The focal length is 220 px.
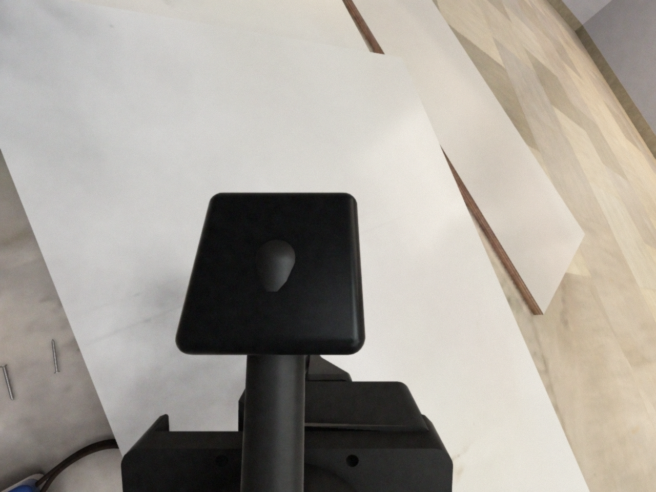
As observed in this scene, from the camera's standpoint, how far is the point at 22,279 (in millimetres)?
217

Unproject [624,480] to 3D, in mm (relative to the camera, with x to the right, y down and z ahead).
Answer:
(702, 556, 517)

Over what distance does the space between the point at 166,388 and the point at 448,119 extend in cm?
86.4

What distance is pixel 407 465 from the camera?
0.07m

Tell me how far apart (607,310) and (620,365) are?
18.9cm

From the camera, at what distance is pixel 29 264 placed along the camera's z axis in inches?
8.75

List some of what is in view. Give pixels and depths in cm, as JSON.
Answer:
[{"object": "blue tape measure", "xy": [34, 483], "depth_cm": 17.2}]

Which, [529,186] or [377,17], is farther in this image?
[529,186]

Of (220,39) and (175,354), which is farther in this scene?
(220,39)

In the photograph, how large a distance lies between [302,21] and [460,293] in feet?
1.95

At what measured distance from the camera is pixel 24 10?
0.17 metres

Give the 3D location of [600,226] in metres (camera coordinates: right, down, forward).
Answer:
(1.309, -0.095, 1.048)

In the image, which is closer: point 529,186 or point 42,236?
point 42,236

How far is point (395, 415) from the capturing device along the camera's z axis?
7.7 cm

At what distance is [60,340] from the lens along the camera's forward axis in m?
0.21

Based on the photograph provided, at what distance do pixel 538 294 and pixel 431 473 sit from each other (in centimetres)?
73.1

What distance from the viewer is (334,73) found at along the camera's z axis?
0.31 metres

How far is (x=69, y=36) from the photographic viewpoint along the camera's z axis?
178mm
